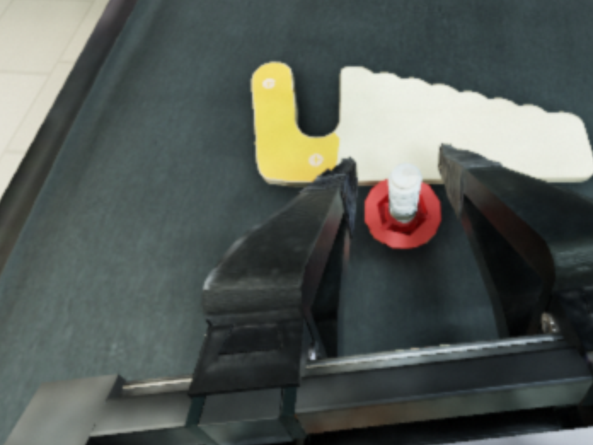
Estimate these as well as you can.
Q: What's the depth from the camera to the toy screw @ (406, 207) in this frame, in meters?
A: Approximately 0.137 m
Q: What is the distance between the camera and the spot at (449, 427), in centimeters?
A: Approximately 7.9 cm
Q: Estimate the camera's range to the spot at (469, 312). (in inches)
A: Approximately 5.8 in
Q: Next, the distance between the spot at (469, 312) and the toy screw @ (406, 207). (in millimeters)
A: Approximately 54 mm
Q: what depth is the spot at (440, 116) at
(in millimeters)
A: Approximately 171 mm
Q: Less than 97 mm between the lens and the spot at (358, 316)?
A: Nope
